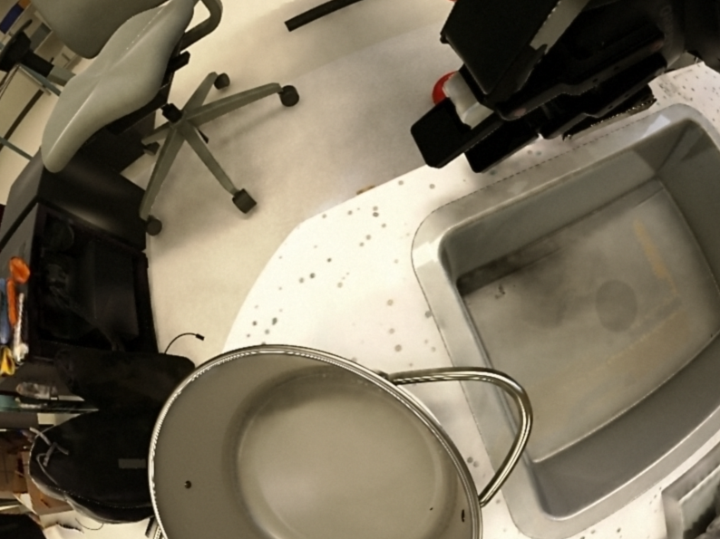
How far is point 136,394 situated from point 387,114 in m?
0.972

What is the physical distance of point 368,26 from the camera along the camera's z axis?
102.0 cm

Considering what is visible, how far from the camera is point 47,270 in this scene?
604 millimetres

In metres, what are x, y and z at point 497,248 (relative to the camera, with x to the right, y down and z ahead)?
(0.088, -0.013, 0.203)

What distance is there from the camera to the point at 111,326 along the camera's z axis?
0.732 m

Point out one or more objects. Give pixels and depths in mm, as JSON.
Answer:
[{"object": "sink basin", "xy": [645, 280], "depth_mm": 184}, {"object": "silver pot", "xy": [279, 450], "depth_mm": 155}]

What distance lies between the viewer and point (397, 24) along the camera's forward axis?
3.242 feet

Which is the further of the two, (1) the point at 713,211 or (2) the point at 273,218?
(2) the point at 273,218

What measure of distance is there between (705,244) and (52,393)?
42.39 inches

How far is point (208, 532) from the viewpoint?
0.114 meters

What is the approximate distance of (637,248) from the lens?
0.191 m

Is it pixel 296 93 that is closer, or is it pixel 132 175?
pixel 296 93

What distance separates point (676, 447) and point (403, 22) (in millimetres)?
1330

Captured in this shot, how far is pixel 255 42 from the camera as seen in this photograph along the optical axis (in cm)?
117.3

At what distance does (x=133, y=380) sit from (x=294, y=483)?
0.692 m

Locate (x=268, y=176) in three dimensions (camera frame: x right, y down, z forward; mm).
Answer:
(-264, -270, 924)

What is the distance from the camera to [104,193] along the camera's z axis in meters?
0.843

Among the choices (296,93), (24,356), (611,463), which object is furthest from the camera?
(296,93)
